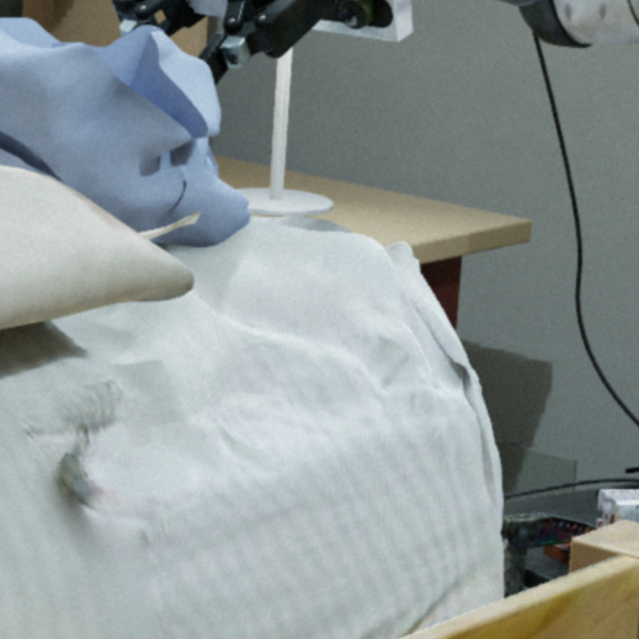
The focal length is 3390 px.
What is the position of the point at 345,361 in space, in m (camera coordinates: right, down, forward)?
(0.015, 0.025, 1.976)

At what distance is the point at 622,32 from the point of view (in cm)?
257.0

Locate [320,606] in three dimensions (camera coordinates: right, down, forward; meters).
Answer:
(0.001, 0.161, 1.902)

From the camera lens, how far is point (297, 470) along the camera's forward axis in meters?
1.904

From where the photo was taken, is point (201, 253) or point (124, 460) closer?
point (124, 460)

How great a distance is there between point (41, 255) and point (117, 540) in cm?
15.6

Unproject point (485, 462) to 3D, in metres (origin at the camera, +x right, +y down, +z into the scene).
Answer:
(0.102, 0.087, 2.082)

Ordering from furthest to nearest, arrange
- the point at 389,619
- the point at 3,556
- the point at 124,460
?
1. the point at 389,619
2. the point at 124,460
3. the point at 3,556

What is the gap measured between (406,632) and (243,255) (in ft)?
0.787

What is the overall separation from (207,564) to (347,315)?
0.233 meters

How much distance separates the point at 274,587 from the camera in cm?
186.9

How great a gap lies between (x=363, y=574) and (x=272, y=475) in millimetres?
94

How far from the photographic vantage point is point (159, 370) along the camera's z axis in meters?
1.858

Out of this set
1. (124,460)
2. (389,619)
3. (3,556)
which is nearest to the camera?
(3,556)

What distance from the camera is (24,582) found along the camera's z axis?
5.613 ft

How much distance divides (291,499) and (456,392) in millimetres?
200

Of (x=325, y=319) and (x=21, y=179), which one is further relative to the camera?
(x=325, y=319)

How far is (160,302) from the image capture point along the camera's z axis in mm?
1887

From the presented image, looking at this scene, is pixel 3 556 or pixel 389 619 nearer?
pixel 3 556

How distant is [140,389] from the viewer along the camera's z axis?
1847mm

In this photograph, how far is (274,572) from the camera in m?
1.871

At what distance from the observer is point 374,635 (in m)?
1.947

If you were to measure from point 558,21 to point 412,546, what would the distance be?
2.339ft
